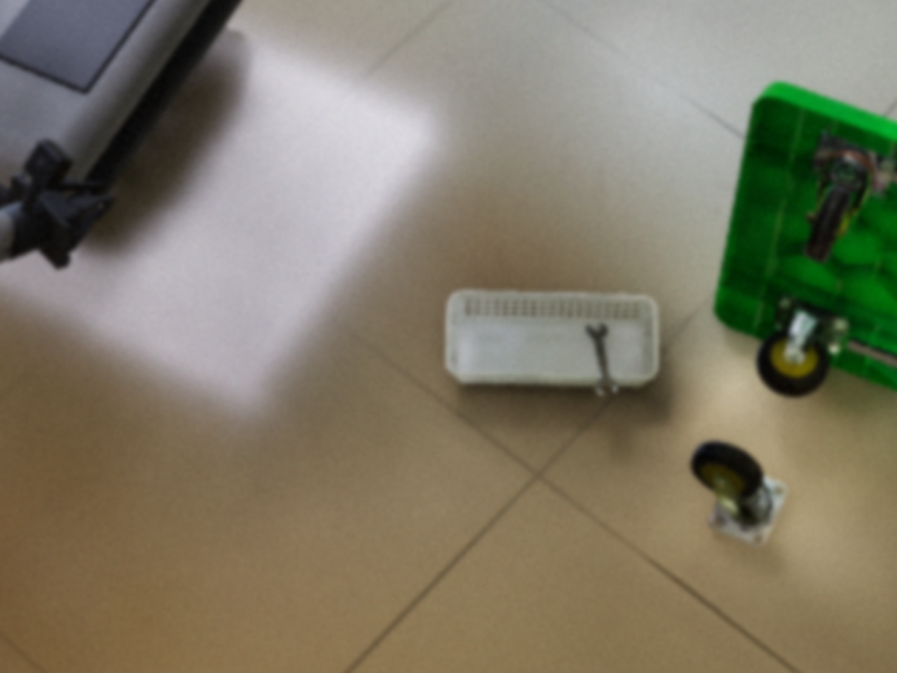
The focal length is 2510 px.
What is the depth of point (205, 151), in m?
3.50
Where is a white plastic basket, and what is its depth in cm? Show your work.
Position in the image: (549, 339)
Opposite edges: (445, 336), (657, 341)
Apparent size = √((657 - 445)² + (341 - 336)²) = 212 px
Actual size ≈ 27.9 cm
Distance from the camera = focal length × actual size / apparent size = 2510 × 27.9 / 212 = 330.3 cm
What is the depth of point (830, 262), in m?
3.19
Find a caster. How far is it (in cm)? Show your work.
Position in the image: (850, 163)
Opposite edges: (820, 260), (859, 144)
Apparent size = √((859 - 820)² + (260 - 144)²) = 122 px
Actual size ≈ 14.6 cm
Distance from the camera = focal length × actual size / apparent size = 2510 × 14.6 / 122 = 300.4 cm
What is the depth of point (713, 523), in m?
3.19
